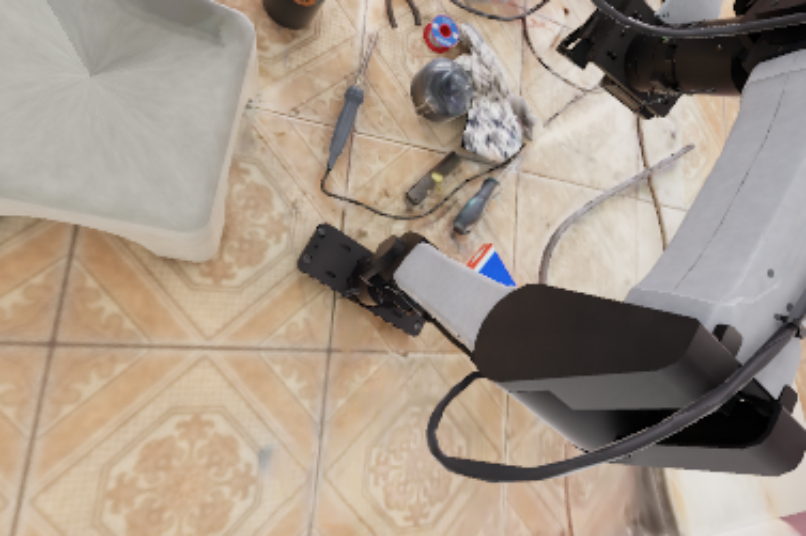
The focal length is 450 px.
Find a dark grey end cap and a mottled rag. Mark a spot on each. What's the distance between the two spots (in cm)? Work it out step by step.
Dark grey end cap: pixel (452, 88), depth: about 65.5 cm
Mottled rag: pixel (490, 131), depth: about 72.0 cm
Offset in the image plane: about 8.7 cm
Depth offset = 72.0 - 65.5 = 6.5 cm
Total distance = sqrt(offset in the image plane^2 + depth offset^2) = sqrt(8.7^2 + 6.5^2) = 10.9 cm
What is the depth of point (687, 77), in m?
0.35
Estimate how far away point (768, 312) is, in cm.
19.4
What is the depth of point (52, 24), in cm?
37.0
